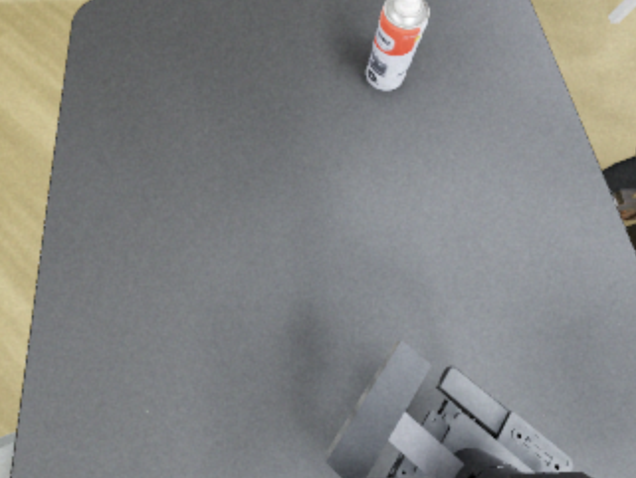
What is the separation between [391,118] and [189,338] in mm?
354

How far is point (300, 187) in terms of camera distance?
0.557 meters

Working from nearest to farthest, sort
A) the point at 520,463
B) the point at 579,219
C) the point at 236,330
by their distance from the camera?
the point at 520,463 → the point at 236,330 → the point at 579,219

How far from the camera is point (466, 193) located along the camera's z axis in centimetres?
56.5

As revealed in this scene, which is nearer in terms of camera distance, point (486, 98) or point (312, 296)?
point (312, 296)

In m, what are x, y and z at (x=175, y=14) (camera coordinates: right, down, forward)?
(-0.212, -0.334, 0.589)

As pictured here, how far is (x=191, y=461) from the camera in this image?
512 mm

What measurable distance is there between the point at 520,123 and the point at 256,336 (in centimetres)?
42.2

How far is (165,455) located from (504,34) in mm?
658

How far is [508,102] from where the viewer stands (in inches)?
23.15

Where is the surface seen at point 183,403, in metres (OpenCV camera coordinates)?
(-0.139, 0.148, 0.518)

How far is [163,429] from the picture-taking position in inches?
20.24

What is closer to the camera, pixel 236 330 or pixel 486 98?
pixel 236 330

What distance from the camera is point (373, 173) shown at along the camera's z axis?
56.4 centimetres

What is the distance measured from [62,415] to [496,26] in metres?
0.713

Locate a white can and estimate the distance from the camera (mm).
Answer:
[397,38], 462 mm

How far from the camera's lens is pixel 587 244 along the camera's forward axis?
1.844 ft

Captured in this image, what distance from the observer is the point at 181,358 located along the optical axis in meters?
0.524
